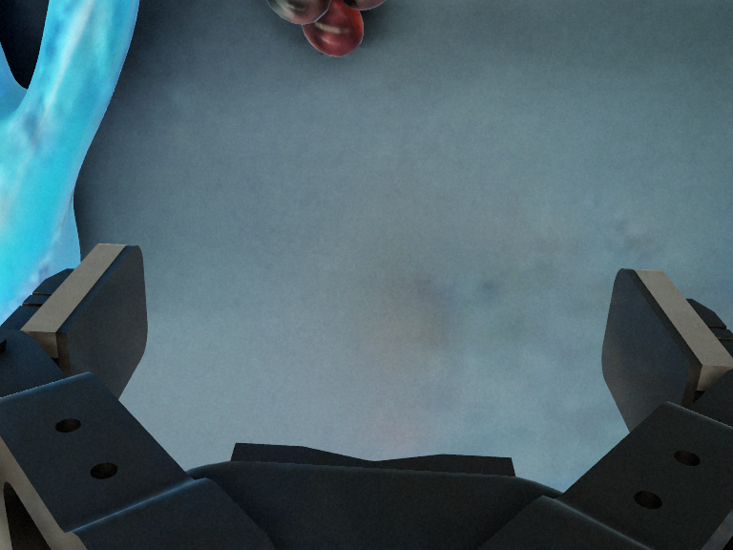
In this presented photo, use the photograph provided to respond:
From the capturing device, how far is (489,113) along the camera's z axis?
0.259 metres

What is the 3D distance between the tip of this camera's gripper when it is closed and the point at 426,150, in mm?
118

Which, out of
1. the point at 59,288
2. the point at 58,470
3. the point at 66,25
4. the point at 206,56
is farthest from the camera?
the point at 206,56

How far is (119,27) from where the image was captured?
0.665 feet

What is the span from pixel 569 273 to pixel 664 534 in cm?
21.6

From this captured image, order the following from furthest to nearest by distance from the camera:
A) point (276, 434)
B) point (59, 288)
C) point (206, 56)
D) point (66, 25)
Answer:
point (276, 434) → point (206, 56) → point (66, 25) → point (59, 288)

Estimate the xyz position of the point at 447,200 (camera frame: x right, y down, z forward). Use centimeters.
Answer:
(2.7, -2.5, 27.0)

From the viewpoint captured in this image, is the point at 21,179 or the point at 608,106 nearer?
the point at 21,179

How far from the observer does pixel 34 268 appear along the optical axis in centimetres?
21.4

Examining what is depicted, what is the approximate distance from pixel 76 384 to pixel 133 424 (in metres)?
0.011

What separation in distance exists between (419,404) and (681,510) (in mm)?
229

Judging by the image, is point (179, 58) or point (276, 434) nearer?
point (179, 58)

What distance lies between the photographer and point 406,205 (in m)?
0.271

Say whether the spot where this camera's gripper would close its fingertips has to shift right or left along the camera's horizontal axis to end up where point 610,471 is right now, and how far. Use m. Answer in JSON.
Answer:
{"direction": "right", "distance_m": 0.022}

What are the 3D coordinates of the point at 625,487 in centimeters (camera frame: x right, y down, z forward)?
(2.4, 2.0, 7.6)

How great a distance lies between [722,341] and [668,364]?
0.014 metres

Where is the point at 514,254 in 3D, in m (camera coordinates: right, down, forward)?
(0.050, -0.007, 0.278)

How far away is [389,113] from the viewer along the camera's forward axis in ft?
0.850

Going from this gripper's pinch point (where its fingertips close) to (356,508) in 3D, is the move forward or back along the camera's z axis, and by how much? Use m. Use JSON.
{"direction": "back", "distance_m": 0.074}

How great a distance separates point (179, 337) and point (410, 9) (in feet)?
0.451

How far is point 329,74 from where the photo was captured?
0.834ft

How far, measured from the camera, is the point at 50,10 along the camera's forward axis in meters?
0.196

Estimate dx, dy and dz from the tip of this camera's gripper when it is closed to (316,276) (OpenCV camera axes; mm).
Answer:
(-19, -3, 126)

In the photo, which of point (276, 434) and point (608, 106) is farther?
point (276, 434)

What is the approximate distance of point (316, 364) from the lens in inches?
11.59

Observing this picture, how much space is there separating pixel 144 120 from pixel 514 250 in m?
0.129

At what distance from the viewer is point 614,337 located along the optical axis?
146 millimetres
